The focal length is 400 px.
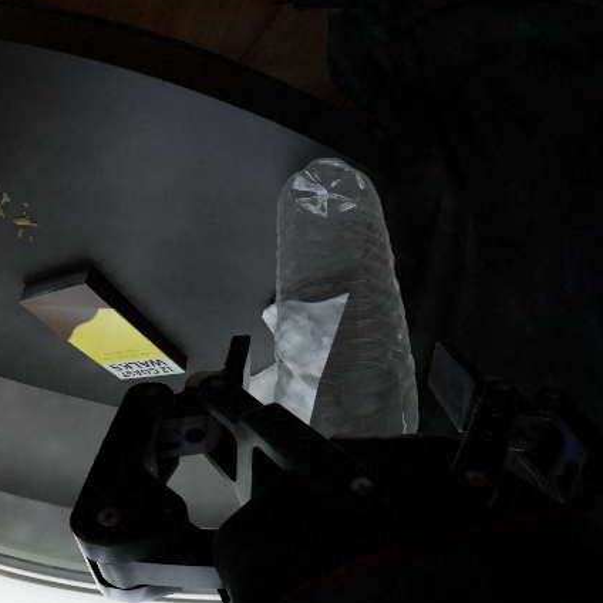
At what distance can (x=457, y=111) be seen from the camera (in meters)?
0.292

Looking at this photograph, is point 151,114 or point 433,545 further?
point 151,114

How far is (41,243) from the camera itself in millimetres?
265

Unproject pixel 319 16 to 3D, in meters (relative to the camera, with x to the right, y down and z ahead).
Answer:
(0.037, -0.438, 0.505)

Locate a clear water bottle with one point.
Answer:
(347,266)

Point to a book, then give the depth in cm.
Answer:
(80, 297), 29.4 cm

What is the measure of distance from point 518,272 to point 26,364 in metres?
0.574

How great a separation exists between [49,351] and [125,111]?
36.3 cm

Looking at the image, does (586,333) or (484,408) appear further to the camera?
(586,333)

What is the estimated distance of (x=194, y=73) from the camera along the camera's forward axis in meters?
0.189

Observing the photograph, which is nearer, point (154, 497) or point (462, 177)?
point (154, 497)

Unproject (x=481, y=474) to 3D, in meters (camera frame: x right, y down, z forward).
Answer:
(0.040, 0.036, 0.075)

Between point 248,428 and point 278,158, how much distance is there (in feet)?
0.564

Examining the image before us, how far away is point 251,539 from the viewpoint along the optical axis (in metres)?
0.064

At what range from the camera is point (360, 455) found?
9.1 cm

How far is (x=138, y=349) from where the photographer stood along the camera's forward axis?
370mm

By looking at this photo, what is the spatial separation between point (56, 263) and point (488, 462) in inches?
12.99

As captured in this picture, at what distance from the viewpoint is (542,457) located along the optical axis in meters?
0.118

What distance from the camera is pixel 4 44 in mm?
135
